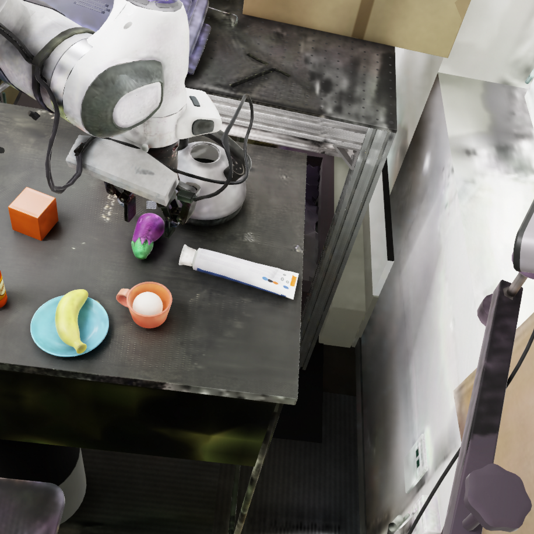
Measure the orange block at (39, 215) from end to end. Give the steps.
Real size ≈ 7.1 cm
Endpoints: (10, 204), (56, 222)
Size in pixels = sqrt((56 - 10)^2 + (222 - 204)^2) = 49 px
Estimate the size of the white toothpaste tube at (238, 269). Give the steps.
Real size ≈ 15.5 cm
Endpoints: (193, 257), (296, 286)
Size in pixels = sqrt((296 - 193)^2 + (286 - 257)^2) = 107 px
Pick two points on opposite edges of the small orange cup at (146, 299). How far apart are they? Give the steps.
Real size ≈ 6.2 cm
Endpoints: (135, 285), (164, 321)
Size in pixels = sqrt((164 - 135)^2 + (321 - 285)^2) = 46 px
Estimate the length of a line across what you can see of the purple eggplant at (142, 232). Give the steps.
Real size ≈ 3.3 cm
Endpoints: (135, 228), (154, 241)
Size in pixels = sqrt((154 - 135)^2 + (241 - 228)^2) = 23 px
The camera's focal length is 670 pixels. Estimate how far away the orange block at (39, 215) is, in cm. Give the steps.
Distance from the camera = focal length * real size / size in pixels = 670 * 7.1 / 49 = 97.1 cm
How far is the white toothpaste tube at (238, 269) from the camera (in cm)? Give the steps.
Distance from the camera = focal length * real size / size in pixels = 670 * 15.5 / 107 = 97.1 cm
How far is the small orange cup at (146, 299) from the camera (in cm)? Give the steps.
Distance from the camera = focal length * real size / size in pixels = 670 * 6.2 / 46 = 90.3 cm
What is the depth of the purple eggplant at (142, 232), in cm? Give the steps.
Distance from the camera = focal length * real size / size in pixels = 670 * 3.3 / 23 = 96.1 cm
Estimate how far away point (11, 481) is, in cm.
74.5
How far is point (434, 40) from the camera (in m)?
1.311
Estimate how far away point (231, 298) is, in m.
0.967
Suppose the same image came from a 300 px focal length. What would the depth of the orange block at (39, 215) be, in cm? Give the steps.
Distance from the camera = focal length * real size / size in pixels = 300 * 7.1 / 49 = 43.5 cm
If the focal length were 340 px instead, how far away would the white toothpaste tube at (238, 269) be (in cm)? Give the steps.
Distance from the camera = focal length * real size / size in pixels = 340 * 15.5 / 107 = 49.3 cm
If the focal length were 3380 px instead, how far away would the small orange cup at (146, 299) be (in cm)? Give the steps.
Distance from the camera = focal length * real size / size in pixels = 3380 * 6.2 / 46 = 455.6 cm
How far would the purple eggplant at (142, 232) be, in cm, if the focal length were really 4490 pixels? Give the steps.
Distance from the camera = focal length * real size / size in pixels = 4490 * 3.3 / 23 = 644.2 cm
